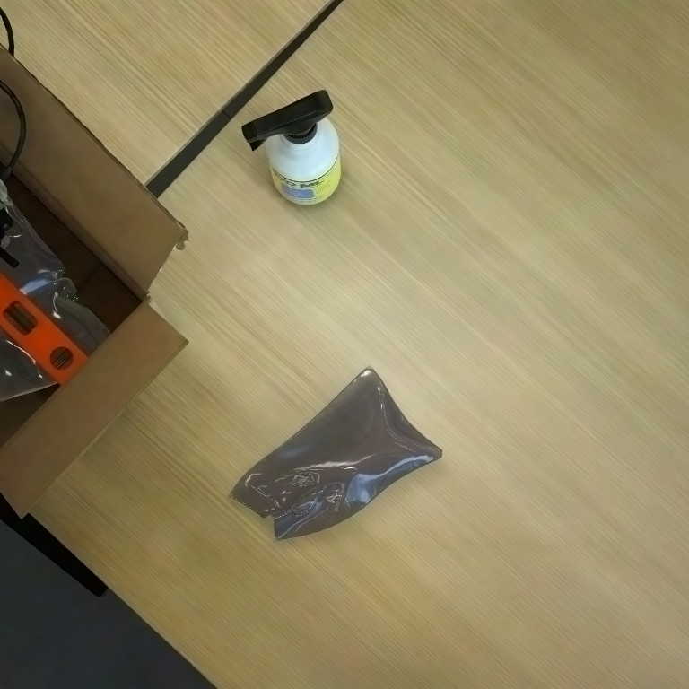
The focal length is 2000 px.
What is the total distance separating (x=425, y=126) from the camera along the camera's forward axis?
1.990 metres

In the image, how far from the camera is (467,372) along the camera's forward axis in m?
1.956

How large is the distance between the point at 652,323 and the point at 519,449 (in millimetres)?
181

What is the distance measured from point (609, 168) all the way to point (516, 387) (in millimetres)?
238

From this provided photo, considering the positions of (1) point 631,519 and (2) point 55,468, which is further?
(1) point 631,519

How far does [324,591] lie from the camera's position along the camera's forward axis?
1930 millimetres

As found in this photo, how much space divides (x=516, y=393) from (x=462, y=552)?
16.3 centimetres

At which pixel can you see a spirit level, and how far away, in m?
(46, 347), 1.856 m

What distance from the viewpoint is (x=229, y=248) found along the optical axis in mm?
1976

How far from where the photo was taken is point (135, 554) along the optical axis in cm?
193.6

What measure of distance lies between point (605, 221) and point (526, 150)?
10.5cm

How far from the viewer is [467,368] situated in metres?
1.957

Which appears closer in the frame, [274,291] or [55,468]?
[55,468]

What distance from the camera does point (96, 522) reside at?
6.368 feet

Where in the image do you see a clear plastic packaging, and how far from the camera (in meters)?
(300, 477), 1.892 meters

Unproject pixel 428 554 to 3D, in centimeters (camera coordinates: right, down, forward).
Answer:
(8.1, 20.3, 193.3)

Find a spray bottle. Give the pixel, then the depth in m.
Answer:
(309,178), 1.861 m

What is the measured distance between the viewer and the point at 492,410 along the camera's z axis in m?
1.951

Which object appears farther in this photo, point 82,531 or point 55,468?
point 82,531

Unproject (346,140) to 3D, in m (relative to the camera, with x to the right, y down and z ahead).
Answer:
(0.002, -0.203, 1.989)
